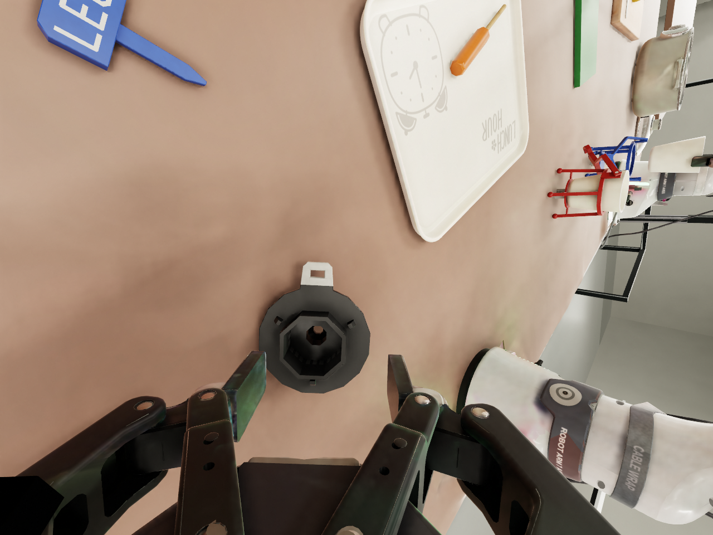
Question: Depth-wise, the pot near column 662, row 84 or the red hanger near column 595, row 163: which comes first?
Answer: red hanger

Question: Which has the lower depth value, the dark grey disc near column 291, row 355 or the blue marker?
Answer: blue marker

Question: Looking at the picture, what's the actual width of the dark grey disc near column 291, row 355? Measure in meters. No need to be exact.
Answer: 0.08

